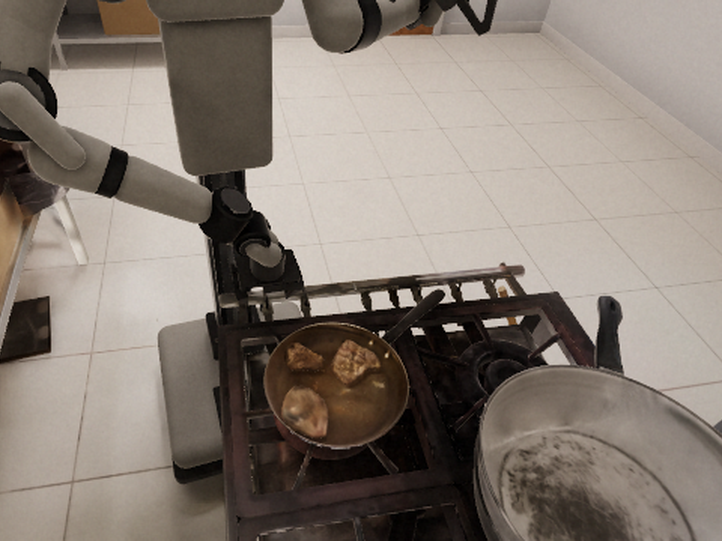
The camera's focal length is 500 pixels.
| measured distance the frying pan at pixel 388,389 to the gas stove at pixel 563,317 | 37.8 cm |
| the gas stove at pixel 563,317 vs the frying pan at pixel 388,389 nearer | The frying pan |
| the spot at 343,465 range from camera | 82.4 cm |
